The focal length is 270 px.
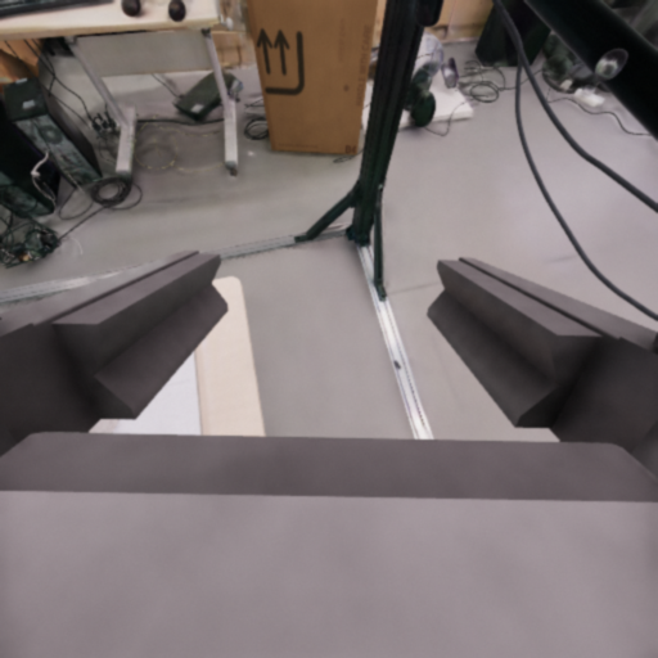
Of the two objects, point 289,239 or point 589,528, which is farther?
point 289,239

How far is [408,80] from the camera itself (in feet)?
2.488

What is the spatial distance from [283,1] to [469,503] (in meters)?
1.642

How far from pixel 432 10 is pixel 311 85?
90.3cm

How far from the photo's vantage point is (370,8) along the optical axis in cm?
105.1

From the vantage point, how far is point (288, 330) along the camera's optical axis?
122.0 cm

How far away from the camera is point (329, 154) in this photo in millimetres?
1614

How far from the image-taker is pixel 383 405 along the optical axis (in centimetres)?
112.1

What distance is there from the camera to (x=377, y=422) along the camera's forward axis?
3.601 ft

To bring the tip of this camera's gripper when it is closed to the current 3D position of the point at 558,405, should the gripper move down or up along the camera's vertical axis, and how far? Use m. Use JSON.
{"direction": "down", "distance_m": 0.036}

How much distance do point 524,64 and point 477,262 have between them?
585mm

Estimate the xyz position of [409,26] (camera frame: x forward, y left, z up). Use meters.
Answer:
(0.649, -0.193, 0.725)

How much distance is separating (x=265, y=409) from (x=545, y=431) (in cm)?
114.7

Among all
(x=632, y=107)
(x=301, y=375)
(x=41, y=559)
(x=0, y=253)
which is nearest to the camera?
(x=41, y=559)

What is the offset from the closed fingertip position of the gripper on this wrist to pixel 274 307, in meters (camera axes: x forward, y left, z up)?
(1.148, 0.253, 0.077)

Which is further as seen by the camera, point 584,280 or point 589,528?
point 584,280

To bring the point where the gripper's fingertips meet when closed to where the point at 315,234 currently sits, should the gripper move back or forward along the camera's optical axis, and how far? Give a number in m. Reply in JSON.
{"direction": "forward", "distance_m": 1.224}

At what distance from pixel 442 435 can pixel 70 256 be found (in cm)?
189.6

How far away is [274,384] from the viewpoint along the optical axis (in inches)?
44.70

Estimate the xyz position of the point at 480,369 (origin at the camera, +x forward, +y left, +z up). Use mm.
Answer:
(67, -37, -10)

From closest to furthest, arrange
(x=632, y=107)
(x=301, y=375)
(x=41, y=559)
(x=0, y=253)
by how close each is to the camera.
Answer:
(x=41, y=559) < (x=632, y=107) < (x=301, y=375) < (x=0, y=253)

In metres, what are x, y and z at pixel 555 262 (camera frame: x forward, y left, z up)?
(1.399, -1.171, 0.342)

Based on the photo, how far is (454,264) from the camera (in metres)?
0.089

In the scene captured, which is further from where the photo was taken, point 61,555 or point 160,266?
point 160,266

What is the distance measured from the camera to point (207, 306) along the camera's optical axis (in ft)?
0.293

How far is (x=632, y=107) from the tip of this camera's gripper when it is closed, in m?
0.463

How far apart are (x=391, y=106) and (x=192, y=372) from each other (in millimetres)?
920
